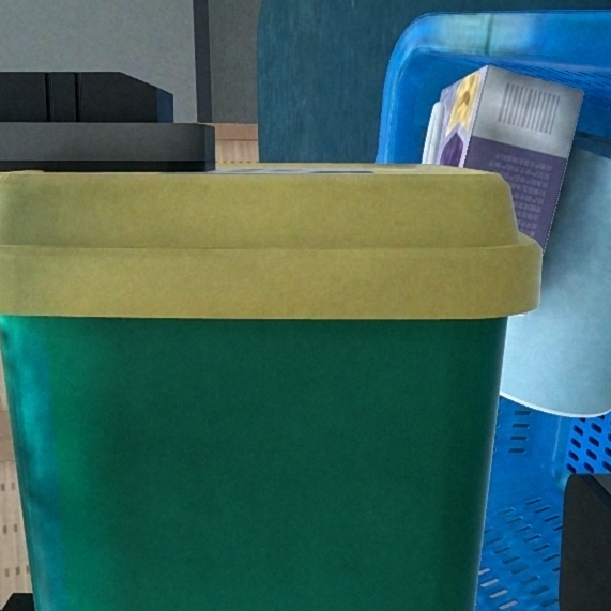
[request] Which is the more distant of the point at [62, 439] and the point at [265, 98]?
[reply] point at [265, 98]
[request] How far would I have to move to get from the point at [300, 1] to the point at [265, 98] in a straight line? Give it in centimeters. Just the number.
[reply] 13.7
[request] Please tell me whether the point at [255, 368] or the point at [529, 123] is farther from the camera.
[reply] point at [529, 123]
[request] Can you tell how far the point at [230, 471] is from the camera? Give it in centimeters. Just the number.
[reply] 9.8
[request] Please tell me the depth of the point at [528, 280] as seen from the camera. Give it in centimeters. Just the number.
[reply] 9.2
